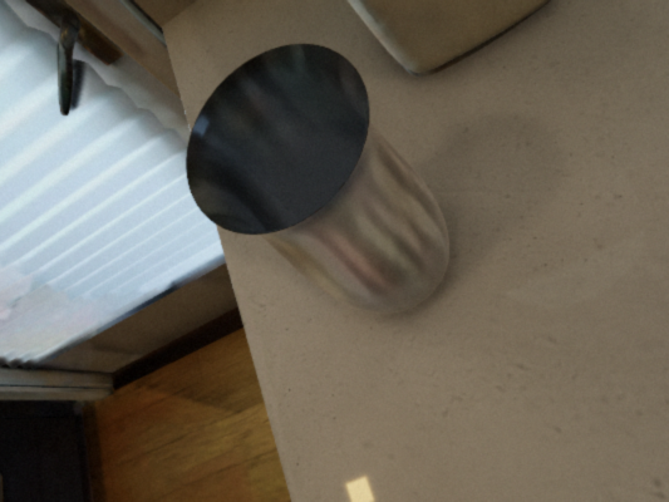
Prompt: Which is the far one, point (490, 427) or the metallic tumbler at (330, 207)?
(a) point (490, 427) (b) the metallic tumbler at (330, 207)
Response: a

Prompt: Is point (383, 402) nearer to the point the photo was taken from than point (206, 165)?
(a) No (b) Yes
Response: a

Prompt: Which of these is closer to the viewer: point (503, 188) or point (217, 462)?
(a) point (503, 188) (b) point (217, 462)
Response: a

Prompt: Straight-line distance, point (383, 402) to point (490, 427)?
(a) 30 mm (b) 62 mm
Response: b

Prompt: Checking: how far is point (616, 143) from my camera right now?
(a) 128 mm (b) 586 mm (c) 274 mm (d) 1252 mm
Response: c

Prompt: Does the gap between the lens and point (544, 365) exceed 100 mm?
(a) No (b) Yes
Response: b

